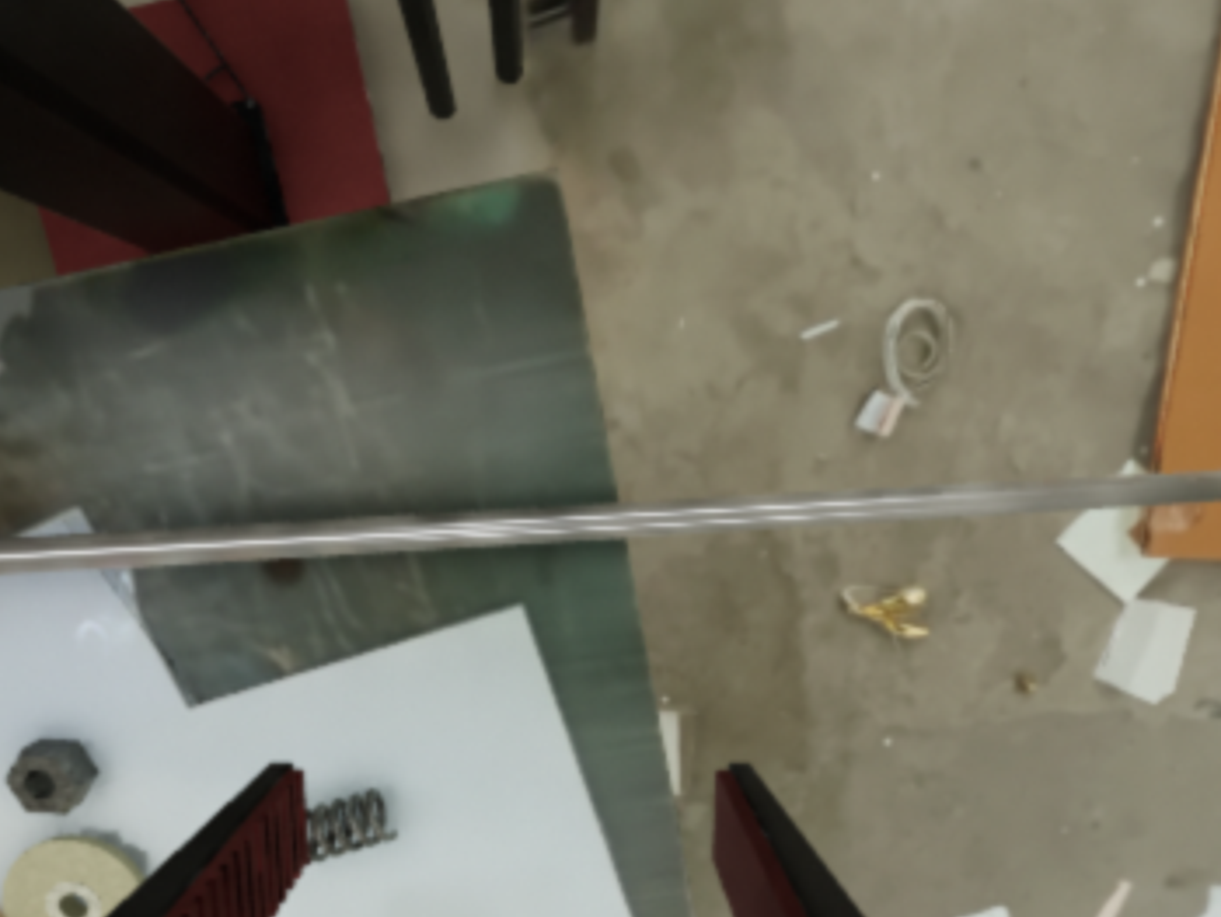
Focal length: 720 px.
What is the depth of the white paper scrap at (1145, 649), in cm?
106.5
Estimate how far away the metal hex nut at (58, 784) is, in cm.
31.9
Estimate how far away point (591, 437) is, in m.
0.301
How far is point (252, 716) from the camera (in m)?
0.324
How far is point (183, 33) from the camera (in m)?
0.928
